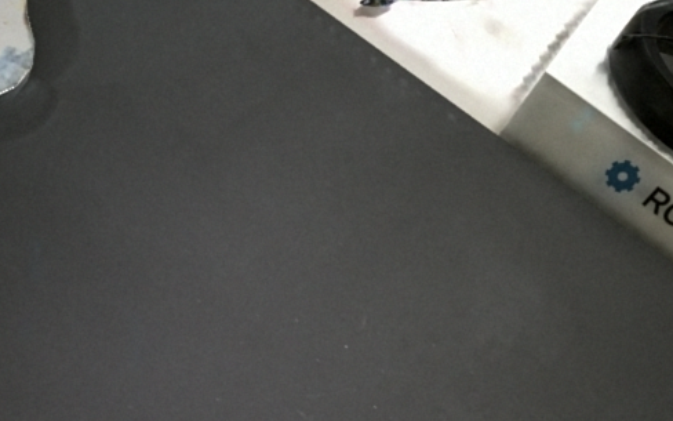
What distance is the spot at (488, 202) from the camera at?
(a) 4.1 ft
(b) 6.0 ft
a
How far is it from the spot at (185, 57) over to the spot at (297, 181)?
(a) 0.5 ft
(b) 0.3 ft
a
As seen in the photo, which lies farther from the camera: the spot at (148, 370) or the spot at (650, 69)?
(a) the spot at (148, 370)
(b) the spot at (650, 69)
b
Check whether the distance from the camera to the spot at (156, 26) exceeds 1.9 ft.
(a) No
(b) Yes
b
How far would I have to move to get from the spot at (156, 26) to the spot at (488, 202) in a straight line?
(a) 0.8 ft
(b) 1.2 ft
b
What's the length of the vector from the spot at (650, 69) to the spot at (243, 162)?
(a) 0.2 ft
(b) 0.7 ft
(c) 1.3 ft
(d) 0.3 ft
c
